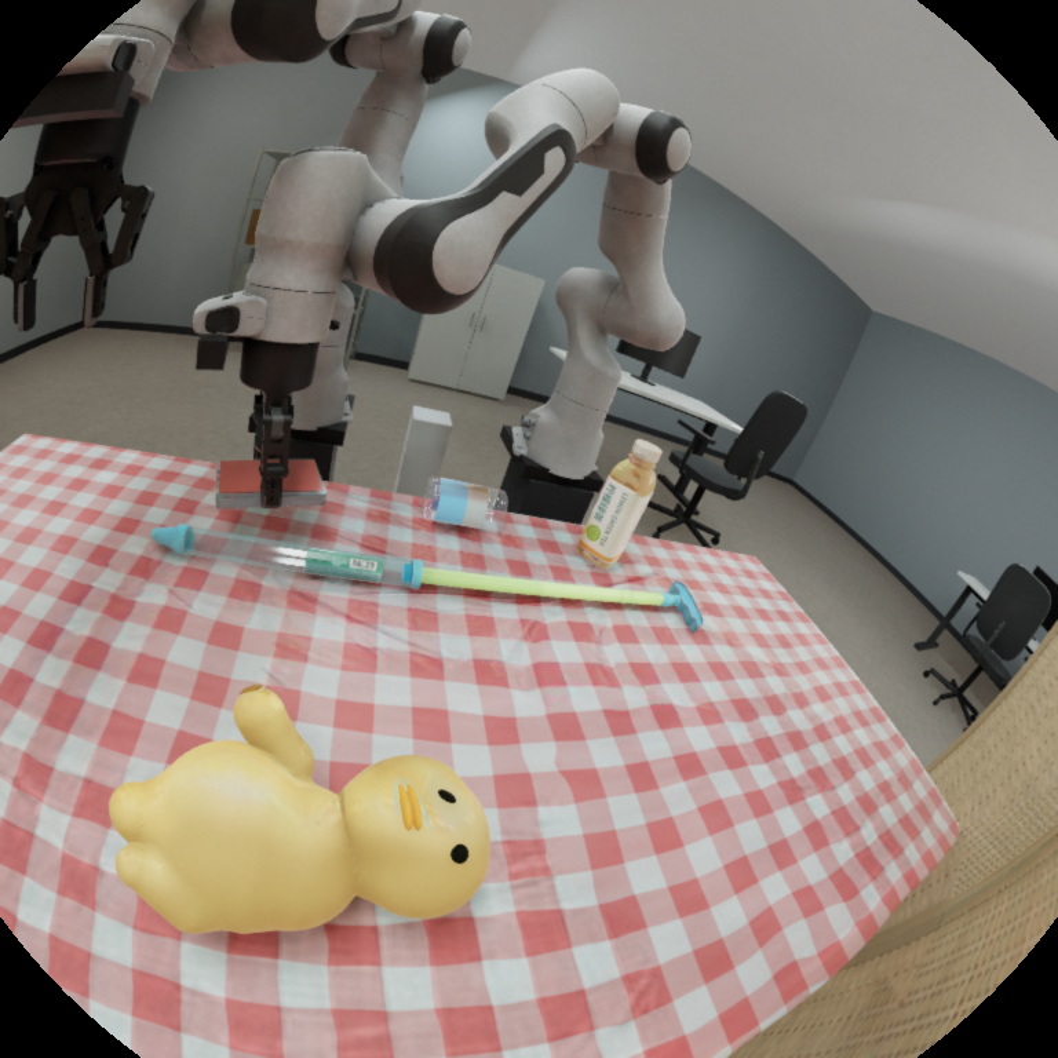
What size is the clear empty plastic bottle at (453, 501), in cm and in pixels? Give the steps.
Actual size ≈ 11.3 cm
Endpoints: (423, 496), (506, 510)
Size in pixels = sqrt((506 - 423)^2 + (510 - 496)^2) = 84 px
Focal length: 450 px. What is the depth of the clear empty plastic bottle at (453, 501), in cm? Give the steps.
Distance = focal length * actual size / size in pixels = 450 * 11.3 / 84 = 60.5 cm
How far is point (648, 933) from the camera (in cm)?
22.9
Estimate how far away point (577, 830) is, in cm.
29.9
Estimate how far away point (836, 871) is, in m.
0.290
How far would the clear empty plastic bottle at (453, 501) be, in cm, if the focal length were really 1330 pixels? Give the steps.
Distance = focal length * actual size / size in pixels = 1330 * 11.3 / 84 = 178.9 cm
